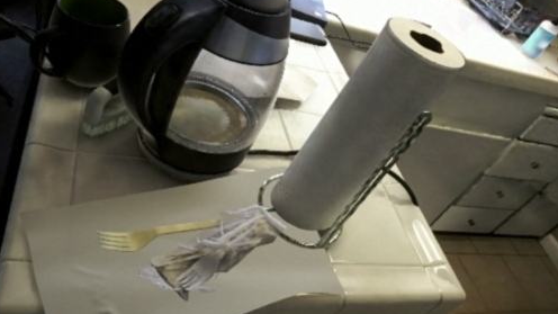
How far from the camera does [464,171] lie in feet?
5.921

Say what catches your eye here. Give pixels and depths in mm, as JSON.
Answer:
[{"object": "glass electric kettle", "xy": [224, 24], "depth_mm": 442}, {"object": "dish rack", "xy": [492, 14], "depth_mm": 1844}, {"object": "black mug", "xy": [84, 16], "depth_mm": 625}, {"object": "cream fork", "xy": [141, 236], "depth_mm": 481}]

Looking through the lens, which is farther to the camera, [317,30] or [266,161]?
[317,30]

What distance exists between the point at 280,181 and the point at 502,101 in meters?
1.263

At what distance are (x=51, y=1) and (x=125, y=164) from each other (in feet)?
3.367

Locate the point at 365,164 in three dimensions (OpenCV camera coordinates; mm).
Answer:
(96, 9, 497)

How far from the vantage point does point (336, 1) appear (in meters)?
1.270

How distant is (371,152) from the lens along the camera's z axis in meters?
0.483

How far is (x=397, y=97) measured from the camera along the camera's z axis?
1.414 ft

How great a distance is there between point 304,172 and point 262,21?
185 millimetres

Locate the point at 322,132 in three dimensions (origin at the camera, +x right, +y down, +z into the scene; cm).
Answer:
(5.0, -2.8, 51.1)

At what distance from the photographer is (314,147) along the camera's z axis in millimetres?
521

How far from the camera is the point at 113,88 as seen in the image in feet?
1.801

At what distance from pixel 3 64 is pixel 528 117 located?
5.548 feet

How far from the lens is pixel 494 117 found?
1611mm

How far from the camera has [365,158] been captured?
1.603 ft

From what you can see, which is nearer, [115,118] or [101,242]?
[101,242]

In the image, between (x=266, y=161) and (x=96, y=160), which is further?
(x=266, y=161)
